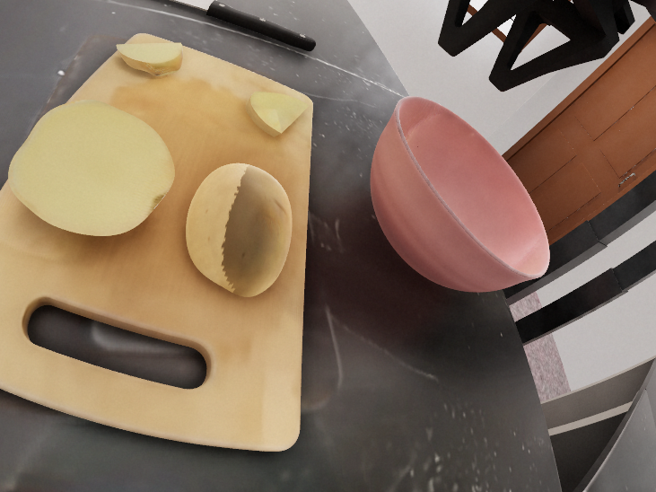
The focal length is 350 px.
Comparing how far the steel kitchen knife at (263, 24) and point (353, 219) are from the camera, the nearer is point (353, 219).
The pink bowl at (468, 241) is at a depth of 6.5 inches.
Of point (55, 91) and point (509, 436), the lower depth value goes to point (55, 91).
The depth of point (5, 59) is 5.7 inches.
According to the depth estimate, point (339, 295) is 7.8 inches from the camera.
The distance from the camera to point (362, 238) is 9.2 inches.
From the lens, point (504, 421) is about 8.3 inches away.
